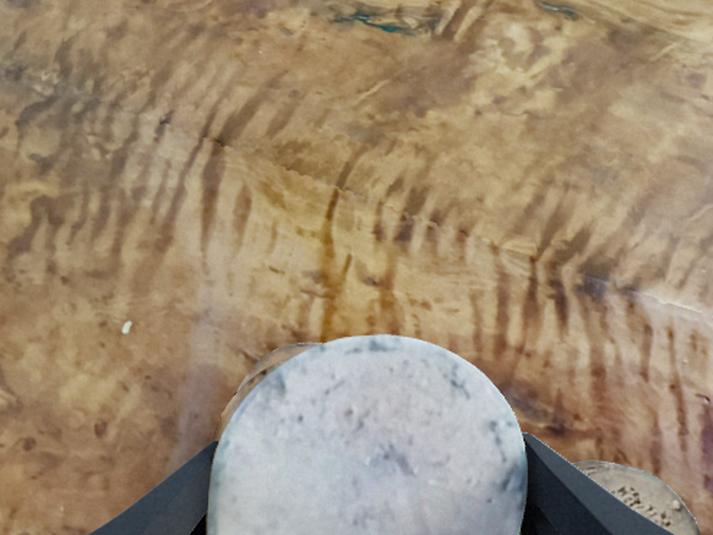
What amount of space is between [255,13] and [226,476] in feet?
0.871

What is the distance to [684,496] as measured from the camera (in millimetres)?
205

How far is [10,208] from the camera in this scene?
0.837ft

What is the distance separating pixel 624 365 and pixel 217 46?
10.51 inches

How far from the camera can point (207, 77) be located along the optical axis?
274 millimetres

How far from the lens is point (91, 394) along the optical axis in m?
0.226

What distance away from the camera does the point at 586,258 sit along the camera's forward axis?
23.6 cm

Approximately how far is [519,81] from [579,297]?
119 mm

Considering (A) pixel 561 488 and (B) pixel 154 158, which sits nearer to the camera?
(A) pixel 561 488

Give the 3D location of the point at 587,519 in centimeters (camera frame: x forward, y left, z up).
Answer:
(7.2, -3.5, -3.8)

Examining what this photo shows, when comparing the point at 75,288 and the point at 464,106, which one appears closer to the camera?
the point at 75,288

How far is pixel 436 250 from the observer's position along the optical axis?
0.788 ft

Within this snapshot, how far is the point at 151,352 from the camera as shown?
0.231 metres

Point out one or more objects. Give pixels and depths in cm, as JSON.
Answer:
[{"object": "wood slice", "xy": [363, 443], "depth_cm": 9.9}]

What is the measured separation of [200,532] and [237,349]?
0.443ft

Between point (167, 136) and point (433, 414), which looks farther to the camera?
point (167, 136)

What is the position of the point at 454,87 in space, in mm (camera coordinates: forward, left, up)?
(266, -52, 96)

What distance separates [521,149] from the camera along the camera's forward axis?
0.834 feet
